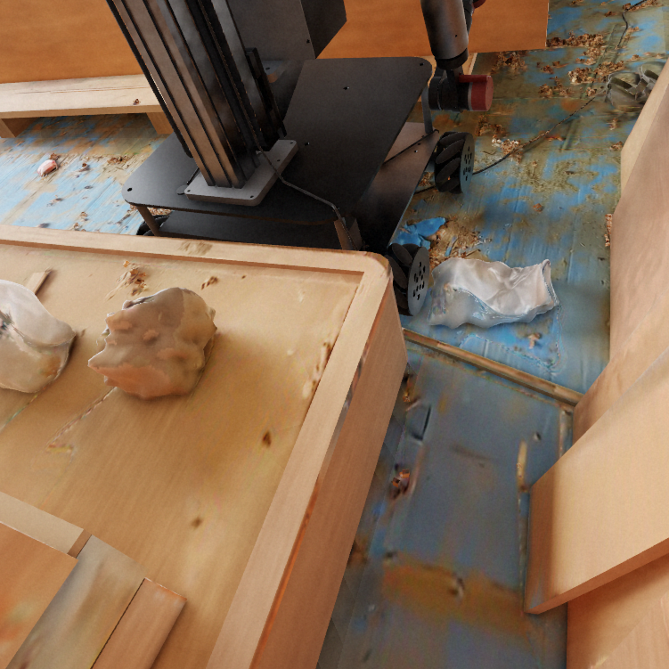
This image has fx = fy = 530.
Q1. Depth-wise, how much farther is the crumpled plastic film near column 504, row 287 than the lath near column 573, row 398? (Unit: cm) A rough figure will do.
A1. 17 cm behind.

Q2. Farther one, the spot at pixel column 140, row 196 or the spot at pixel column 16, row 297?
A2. Looks like the spot at pixel column 140, row 196.

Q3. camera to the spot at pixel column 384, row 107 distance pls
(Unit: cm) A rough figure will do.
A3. I'd estimate 110 cm.

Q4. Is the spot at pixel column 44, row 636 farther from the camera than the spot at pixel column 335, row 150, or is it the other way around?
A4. The spot at pixel column 335, row 150 is further away.

